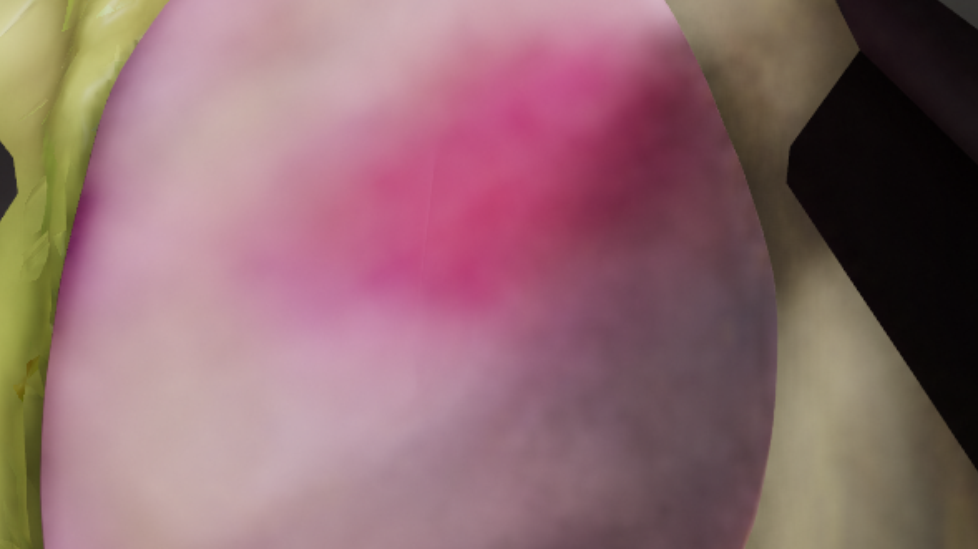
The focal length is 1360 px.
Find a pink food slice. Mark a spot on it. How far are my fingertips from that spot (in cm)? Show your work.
Where the fingertips would meet: pixel (399, 32), depth ~ 10.8 cm
Pink food slice: pixel (342, 481), depth ~ 9.8 cm
Ahead = object depth - fingertip depth = 9.8 - 10.8 = -1.0 cm
Right of the fingertips ~ -0.4 cm
Down from the fingertips ~ 3.3 cm
Straight-line distance = sqrt(ahead**2 + right**2 + down**2) = sqrt((-1.0)**2 + (-0.4)**2 + 3.3**2) = 3.5 cm
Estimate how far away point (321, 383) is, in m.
0.101
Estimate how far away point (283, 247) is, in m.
0.105
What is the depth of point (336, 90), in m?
0.111
